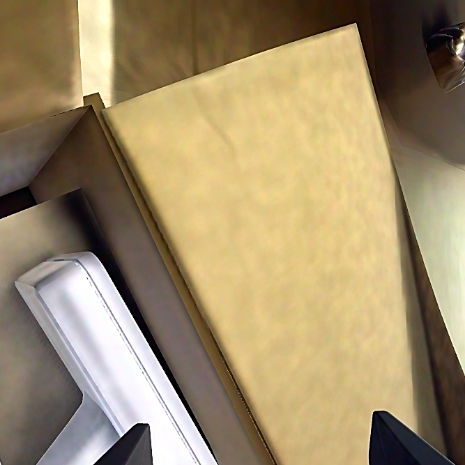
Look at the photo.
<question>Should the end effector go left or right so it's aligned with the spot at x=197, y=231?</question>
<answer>left</answer>
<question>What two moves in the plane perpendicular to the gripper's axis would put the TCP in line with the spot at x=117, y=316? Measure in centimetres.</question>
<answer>left by 6.4, then down by 2.4</answer>
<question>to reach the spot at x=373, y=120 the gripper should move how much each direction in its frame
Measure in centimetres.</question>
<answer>right by 9.2, then up by 5.8, then forward by 23.7</answer>
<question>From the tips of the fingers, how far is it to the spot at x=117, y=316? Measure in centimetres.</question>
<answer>11.4</answer>
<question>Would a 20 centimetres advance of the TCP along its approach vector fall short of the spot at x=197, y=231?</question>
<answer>no</answer>
